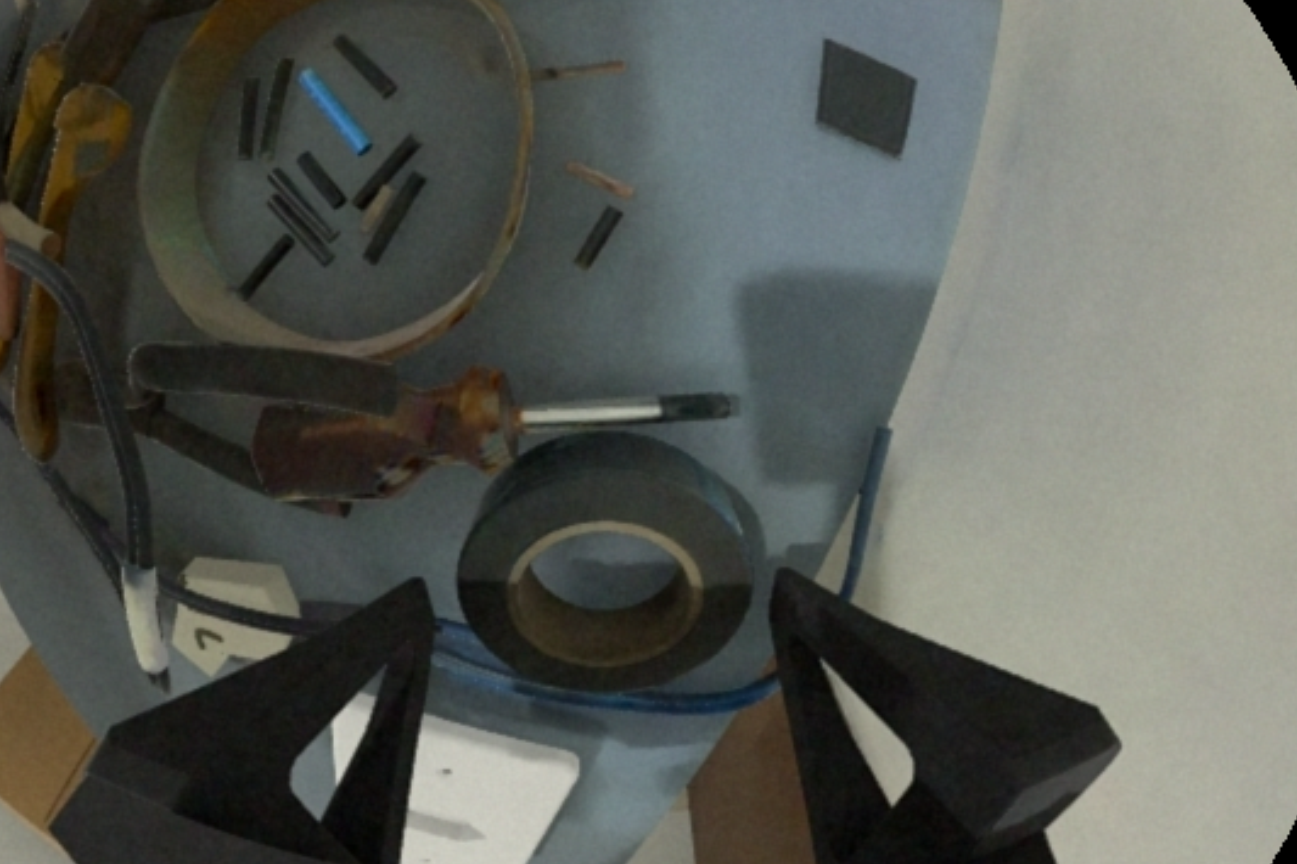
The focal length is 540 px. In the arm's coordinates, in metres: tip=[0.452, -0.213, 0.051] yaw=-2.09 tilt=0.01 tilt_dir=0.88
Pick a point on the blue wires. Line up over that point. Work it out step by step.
Blue wires: pixel (614, 704)
Spot straight below the gripper: (600, 553)
Offset right in the image ≈ 0.002 m
Offset up in the image ≈ -0.054 m
Image right, in the arm's axes = (cos(yaw), sin(yaw)) = (cos(-2.09), sin(-2.09)) = (-0.496, -0.868)
Image up, in the arm's axes = (-sin(yaw), cos(yaw)) = (0.868, -0.496)
Move = offset right × image right + offset up × image up = 0.002 × (-0.496, -0.868) + (-0.054) × (0.868, -0.496) = (-0.048, 0.025) m
Target = tip + move = (0.452, -0.213) + (-0.048, 0.025) = (0.404, -0.188) m
Distance to move = √((-0.048)² + 0.025²) = 0.054 m
Lined up before the move (within 0.02 m)? 0.054 ≥ 0.02, so no
